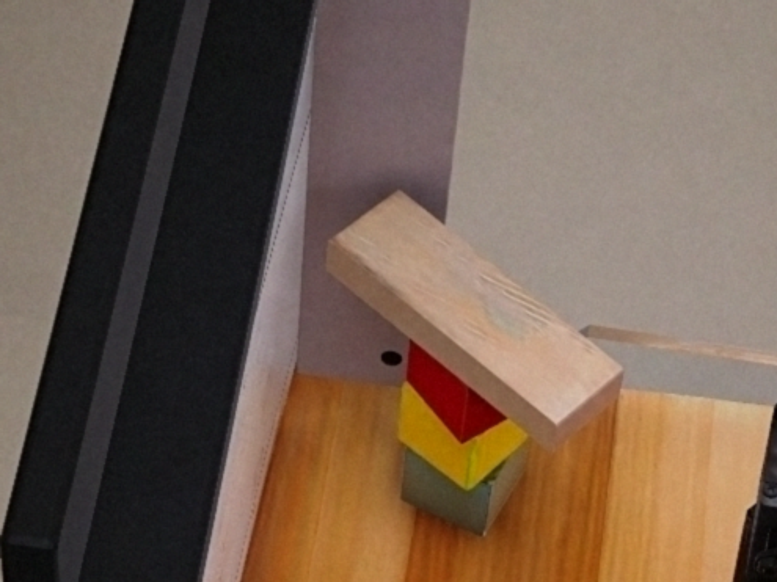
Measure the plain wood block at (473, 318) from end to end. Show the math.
Physical size: about 9.2 cm
Endpoints: (354, 221), (594, 416)
Size in the image = sqrt((594 - 354)^2 + (416 - 221)^2) = 309 px
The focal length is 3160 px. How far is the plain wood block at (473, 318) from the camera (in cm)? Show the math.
Distance = focal length * physical size / size in the image = 3160 * 9.2 / 309 = 94.1 cm
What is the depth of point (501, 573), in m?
0.969
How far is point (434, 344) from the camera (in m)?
0.901
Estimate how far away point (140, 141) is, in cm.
53.8
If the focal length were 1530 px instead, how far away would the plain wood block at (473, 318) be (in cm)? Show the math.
Distance = focal length * physical size / size in the image = 1530 * 9.2 / 309 = 45.6 cm
